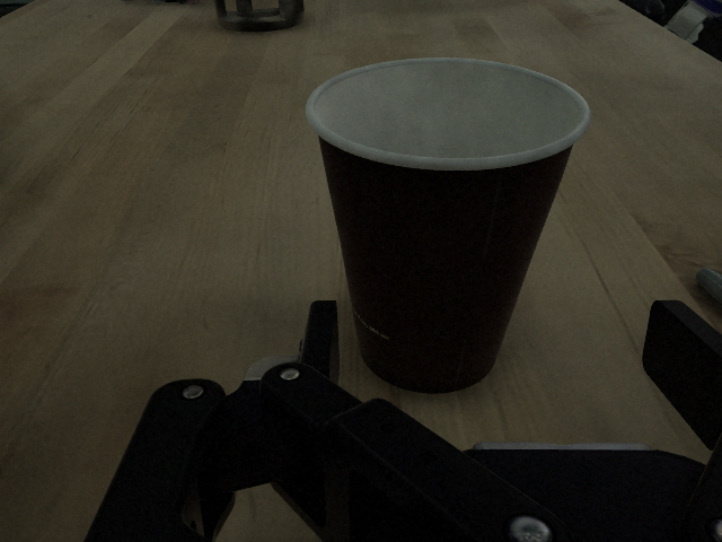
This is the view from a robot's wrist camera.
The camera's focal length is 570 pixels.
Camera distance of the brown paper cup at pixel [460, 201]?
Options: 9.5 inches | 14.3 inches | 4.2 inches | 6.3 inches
6.3 inches

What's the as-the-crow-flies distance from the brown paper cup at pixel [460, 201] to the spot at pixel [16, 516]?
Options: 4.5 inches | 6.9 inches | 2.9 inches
6.9 inches

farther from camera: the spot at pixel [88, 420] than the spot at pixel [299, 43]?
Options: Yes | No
No

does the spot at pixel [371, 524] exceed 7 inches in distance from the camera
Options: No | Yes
No

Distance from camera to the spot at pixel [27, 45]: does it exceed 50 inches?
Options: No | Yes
No

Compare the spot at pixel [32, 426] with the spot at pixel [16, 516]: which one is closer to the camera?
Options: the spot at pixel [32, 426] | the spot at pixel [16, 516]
the spot at pixel [16, 516]

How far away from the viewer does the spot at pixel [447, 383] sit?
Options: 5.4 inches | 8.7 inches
8.7 inches

